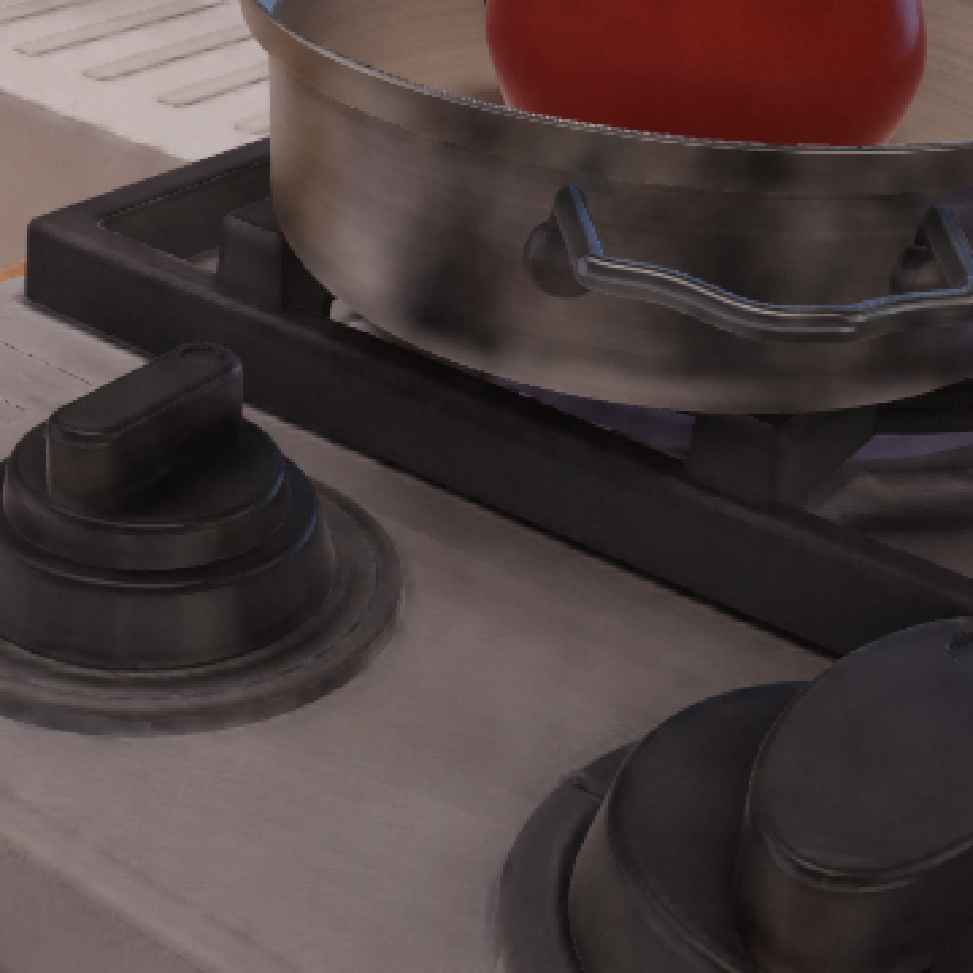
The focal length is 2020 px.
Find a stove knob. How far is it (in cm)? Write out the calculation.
Pixel: (87, 528)
Edge pixels: (65, 405), (204, 667)
Span in the image = sqrt((204 - 65)^2 + (667 - 405)^2) = 297 px
Real span: about 2.7 cm
Depth = focal length * real span / span in the image = 2020 * 2.7 / 297 = 18.4 cm
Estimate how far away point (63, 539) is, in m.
0.18
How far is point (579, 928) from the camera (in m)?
0.15
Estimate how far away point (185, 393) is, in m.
0.19
